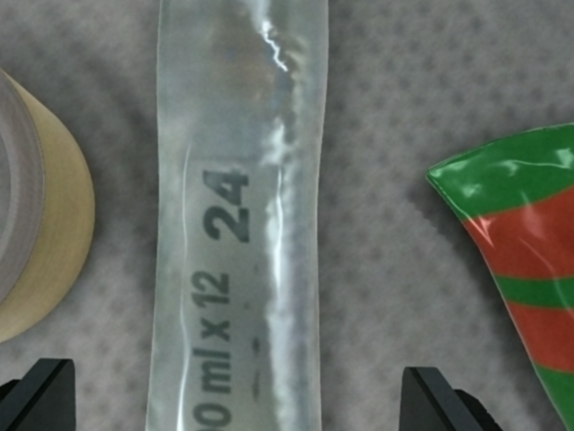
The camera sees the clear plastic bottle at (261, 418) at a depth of 158 mm.
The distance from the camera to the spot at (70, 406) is 141 mm.
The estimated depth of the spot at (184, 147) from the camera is 165 mm.
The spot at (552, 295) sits 190 mm from the camera.
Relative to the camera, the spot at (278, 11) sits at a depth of 167 mm.
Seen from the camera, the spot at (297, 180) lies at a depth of 168 mm.
